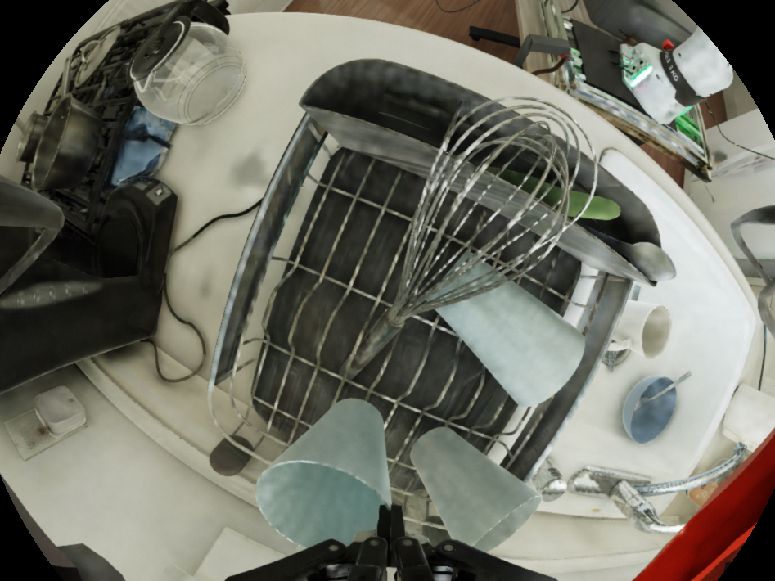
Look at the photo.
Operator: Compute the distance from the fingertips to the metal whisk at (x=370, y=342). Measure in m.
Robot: 0.144 metres from the fingertips.
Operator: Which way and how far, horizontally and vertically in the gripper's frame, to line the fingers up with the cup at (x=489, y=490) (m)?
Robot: The gripper should go 0.080 metres to the right and 0.012 metres down.
